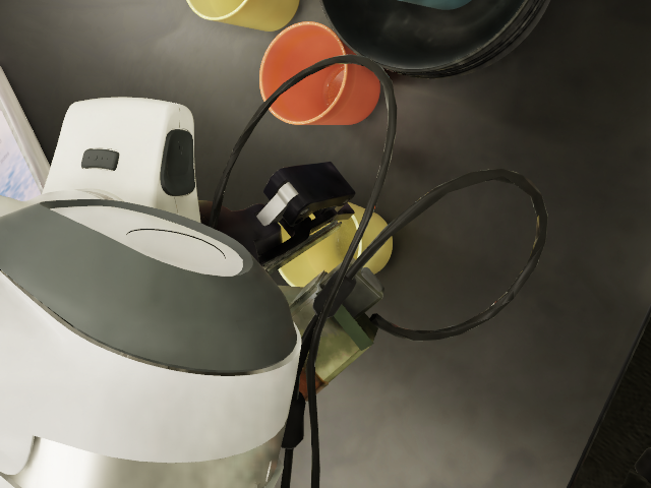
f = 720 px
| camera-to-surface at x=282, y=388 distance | 22 centimetres |
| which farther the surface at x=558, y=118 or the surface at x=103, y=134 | The surface at x=558, y=118 |
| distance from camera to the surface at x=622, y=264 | 51 centimetres |
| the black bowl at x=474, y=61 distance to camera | 48 centimetres |
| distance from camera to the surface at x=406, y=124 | 59 centimetres |
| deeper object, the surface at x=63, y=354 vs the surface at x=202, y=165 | The surface at x=202, y=165 |
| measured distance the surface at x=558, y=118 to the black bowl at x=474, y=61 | 9 centimetres |
